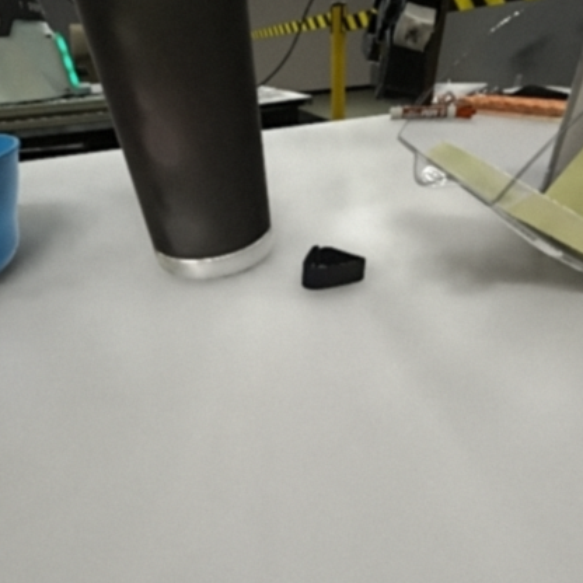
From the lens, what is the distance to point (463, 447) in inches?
4.32

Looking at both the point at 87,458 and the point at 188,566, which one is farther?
the point at 87,458

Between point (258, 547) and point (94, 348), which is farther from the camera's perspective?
point (94, 348)

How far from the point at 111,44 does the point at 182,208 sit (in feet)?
0.226

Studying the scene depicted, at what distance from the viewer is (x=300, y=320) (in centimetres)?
16.1

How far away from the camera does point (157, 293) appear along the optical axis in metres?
0.186

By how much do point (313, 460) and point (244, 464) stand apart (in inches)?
0.83

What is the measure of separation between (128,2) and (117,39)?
0.014m

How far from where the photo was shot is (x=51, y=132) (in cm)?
54.1

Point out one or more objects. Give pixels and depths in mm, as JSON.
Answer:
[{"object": "black clip", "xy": [311, 279], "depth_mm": 173}]

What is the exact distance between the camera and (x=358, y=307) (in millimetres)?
165

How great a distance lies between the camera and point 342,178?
312mm

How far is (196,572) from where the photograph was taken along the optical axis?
0.299 ft

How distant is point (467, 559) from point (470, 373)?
60mm

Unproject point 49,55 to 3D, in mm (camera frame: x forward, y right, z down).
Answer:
(526, -385, -383)

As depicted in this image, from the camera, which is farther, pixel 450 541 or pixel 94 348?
pixel 94 348

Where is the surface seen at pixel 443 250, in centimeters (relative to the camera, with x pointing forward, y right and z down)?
(20.1, 9.1, -2.7)

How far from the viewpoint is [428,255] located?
0.648ft
